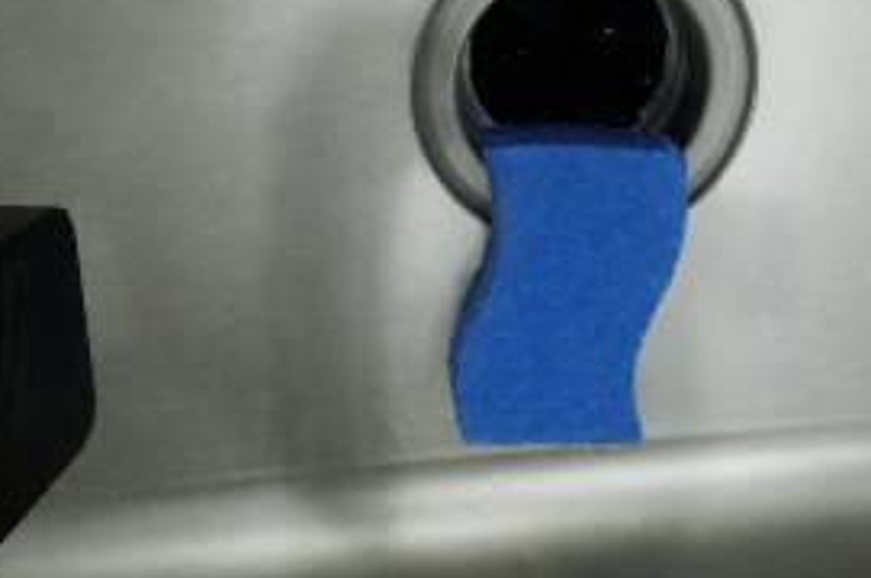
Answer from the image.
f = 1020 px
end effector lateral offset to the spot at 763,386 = Right 83 mm
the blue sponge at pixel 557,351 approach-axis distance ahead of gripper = 226 mm
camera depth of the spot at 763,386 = 397 mm
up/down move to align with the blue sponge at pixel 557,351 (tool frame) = Down 121 mm
